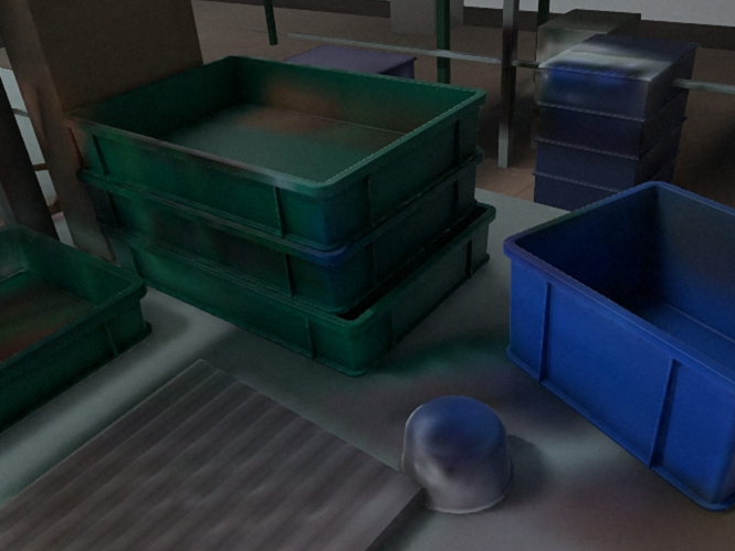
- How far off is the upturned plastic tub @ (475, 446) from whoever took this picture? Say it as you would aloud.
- Forty-five centimetres
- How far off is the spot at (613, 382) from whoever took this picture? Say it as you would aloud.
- Forty-nine centimetres
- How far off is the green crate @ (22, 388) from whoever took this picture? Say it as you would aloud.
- Fifty-seven centimetres
